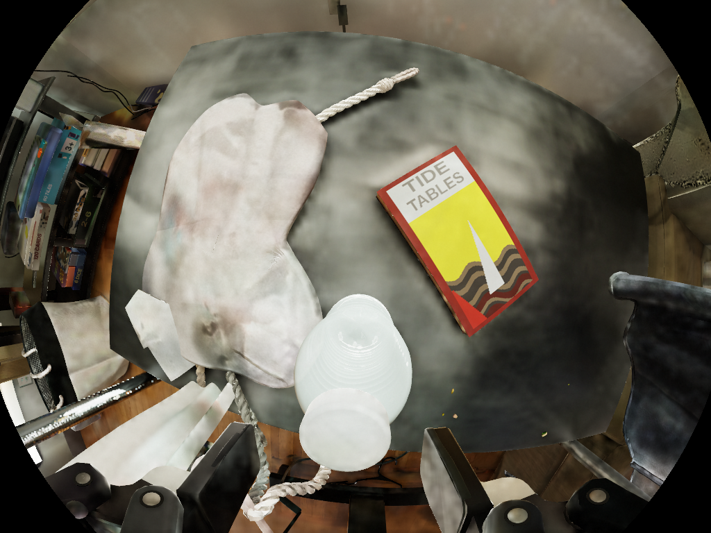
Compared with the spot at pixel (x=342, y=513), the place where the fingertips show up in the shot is higher.
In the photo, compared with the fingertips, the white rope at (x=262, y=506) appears lower.
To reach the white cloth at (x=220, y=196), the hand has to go left.
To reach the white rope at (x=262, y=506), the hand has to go left.
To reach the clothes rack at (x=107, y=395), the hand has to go left.
